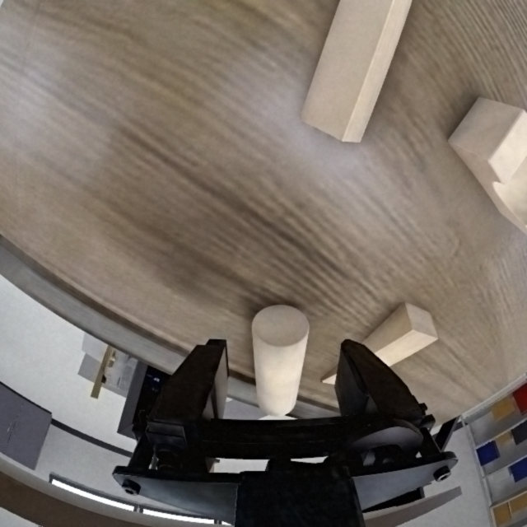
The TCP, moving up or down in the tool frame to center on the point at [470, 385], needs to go 13.5 cm down.
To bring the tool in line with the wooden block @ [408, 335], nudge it right.
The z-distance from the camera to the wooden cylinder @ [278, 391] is 15.2 cm.
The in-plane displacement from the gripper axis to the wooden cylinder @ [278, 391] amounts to 0.1 cm right and 4.1 cm down.
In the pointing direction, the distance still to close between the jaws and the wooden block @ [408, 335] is 2.3 cm.
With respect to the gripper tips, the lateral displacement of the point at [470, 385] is 24.4 cm right.
